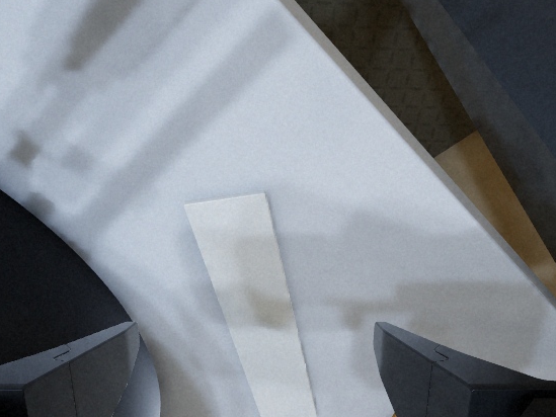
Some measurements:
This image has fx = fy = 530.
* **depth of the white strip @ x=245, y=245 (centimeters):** 26
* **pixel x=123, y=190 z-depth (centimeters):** 24
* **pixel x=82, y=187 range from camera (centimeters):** 24
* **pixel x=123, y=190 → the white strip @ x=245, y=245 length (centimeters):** 6
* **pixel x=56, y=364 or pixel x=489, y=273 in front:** pixel x=56, y=364
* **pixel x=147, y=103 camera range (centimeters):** 21
